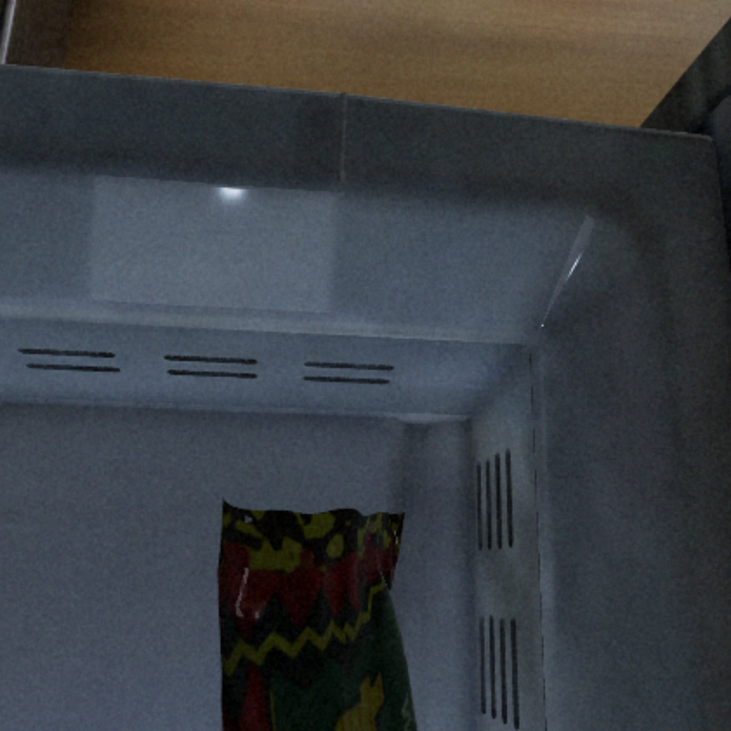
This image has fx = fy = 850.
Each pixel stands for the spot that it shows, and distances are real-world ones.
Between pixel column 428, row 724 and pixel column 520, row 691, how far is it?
about 6.2 cm

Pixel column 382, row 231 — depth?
about 22.5 cm

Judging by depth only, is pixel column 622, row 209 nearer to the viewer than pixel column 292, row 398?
yes

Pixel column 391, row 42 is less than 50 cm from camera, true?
no

